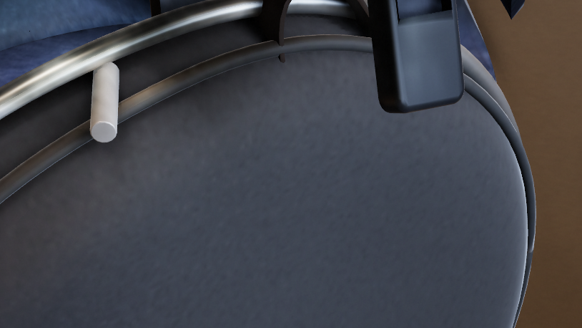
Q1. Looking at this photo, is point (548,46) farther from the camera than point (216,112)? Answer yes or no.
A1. Yes

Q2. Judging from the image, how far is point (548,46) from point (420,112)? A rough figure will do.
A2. Roughly 20 inches

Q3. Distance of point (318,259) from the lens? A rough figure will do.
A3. Roughly 22 inches

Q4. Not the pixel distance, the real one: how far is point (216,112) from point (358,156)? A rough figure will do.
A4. Roughly 2 inches

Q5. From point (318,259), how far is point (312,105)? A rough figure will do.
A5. Roughly 2 inches

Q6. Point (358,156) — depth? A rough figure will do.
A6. Roughly 22 inches

